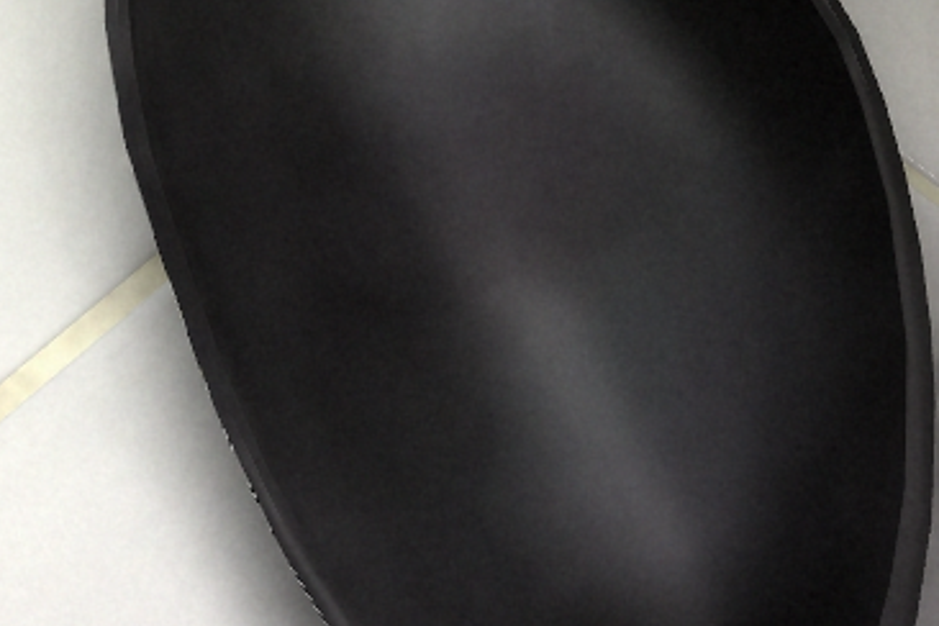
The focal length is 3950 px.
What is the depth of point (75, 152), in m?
0.381
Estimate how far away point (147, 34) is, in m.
0.356
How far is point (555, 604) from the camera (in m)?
0.348
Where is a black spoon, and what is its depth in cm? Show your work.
Position in the image: (578, 85)
Opposite edges: (195, 355), (891, 123)
Apparent size = sqrt((891 - 195)**2 + (355 - 123)**2) = 734 px
Real size ~ 6.3 cm
Distance from the camera = focal length * real size / apparent size = 3950 * 6.3 / 734 = 33.9 cm
